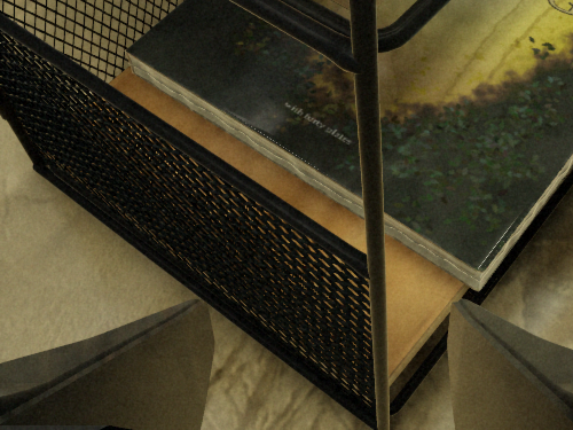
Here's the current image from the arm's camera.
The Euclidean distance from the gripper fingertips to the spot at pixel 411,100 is 6.1 inches.
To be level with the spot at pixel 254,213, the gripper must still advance 2.2 inches.
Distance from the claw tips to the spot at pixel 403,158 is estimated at 5.4 inches.
